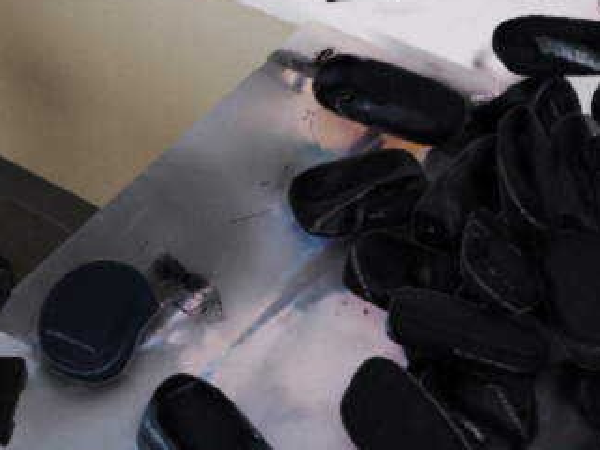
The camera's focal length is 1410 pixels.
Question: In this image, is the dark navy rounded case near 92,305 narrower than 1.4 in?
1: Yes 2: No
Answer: 2

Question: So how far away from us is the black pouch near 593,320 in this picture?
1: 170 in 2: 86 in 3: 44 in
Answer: 3

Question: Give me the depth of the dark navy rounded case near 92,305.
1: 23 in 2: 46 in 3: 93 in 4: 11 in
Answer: 2

